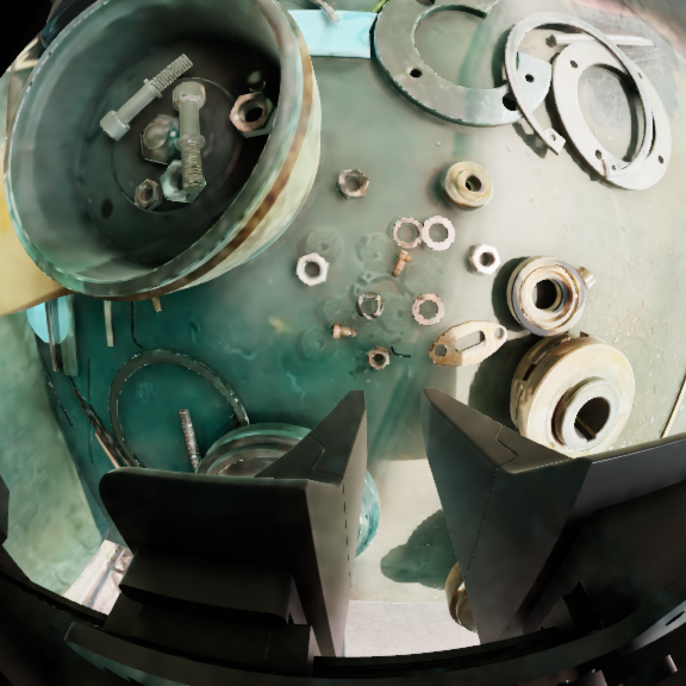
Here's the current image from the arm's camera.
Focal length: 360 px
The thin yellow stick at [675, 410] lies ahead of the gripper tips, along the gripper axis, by 4.0 cm.
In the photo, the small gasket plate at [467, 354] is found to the right of the gripper.
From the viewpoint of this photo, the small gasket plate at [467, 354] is 15.0 cm away.
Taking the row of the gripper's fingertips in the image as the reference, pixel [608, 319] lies above it.
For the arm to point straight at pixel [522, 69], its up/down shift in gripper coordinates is 13.0 cm up.
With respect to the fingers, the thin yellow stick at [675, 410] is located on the right.
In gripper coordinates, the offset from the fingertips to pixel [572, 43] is 9.5 cm to the right, 15.7 cm up and 5.6 cm forward.
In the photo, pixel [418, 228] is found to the right of the gripper.
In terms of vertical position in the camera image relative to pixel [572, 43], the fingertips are further down.
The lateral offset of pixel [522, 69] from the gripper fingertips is 6.2 cm to the right.
